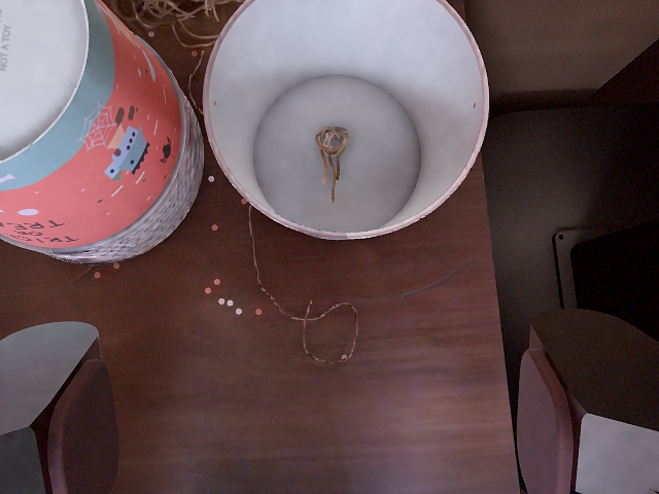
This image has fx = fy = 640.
<question>I'm checking: point <148, 361> further than 200 mm from the camera?</question>
<answer>Yes.</answer>
<question>Judging from the image, how far is point <613, 395> from point <474, 24>?</question>
<answer>690 mm.</answer>
<question>Please compare point <220, 70> and point <285, 451> and say which is nearer to the camera.</question>
<answer>Point <220, 70>.</answer>
<question>How much distance separates the camera from point <410, 416>?</question>
<answer>479 mm.</answer>
<question>Of point <613, 395> and point <474, 24>, which lies nearer to the camera?</question>
<answer>Point <613, 395>.</answer>
